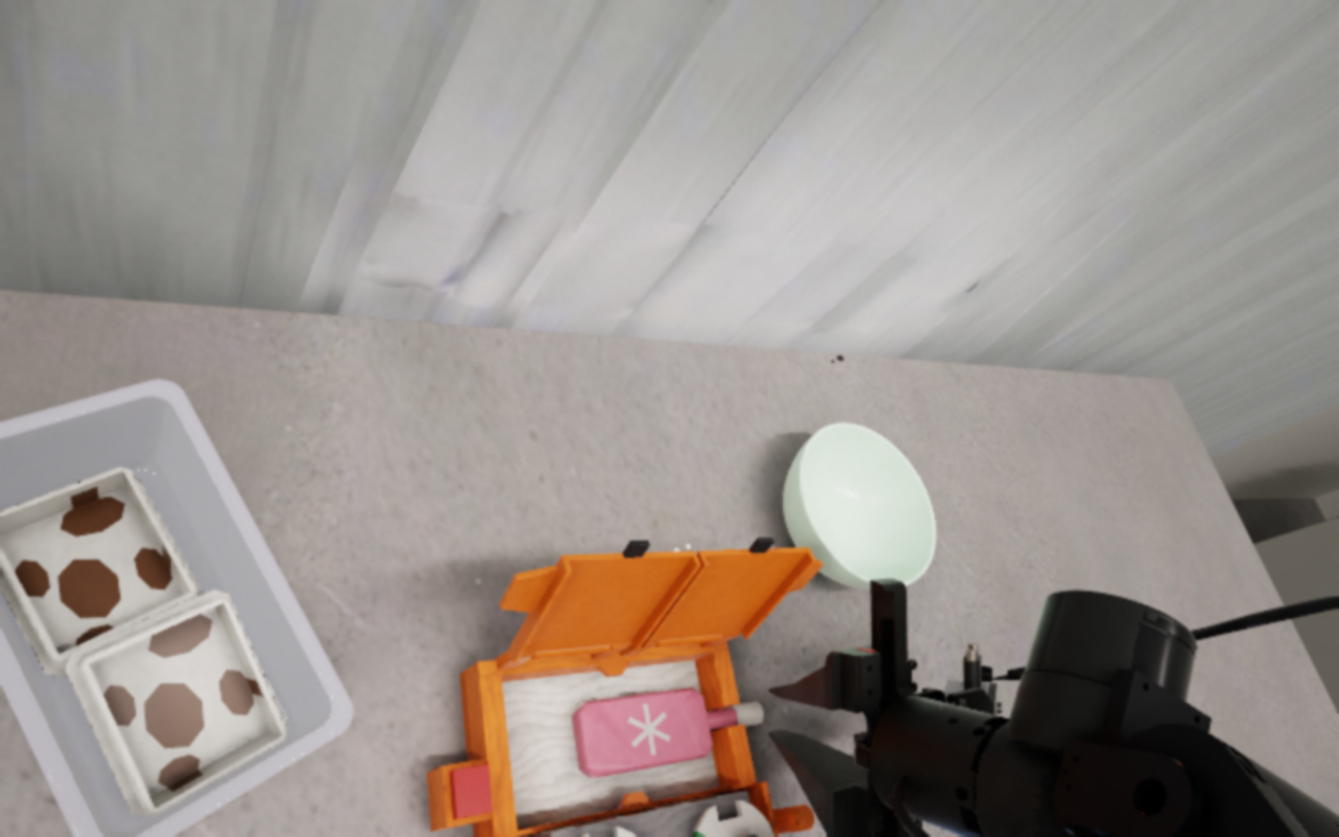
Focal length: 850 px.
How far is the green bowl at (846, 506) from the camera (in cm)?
61.8
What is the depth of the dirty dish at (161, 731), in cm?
37.7
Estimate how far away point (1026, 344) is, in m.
0.905
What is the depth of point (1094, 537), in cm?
83.4
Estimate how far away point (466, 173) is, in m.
0.468
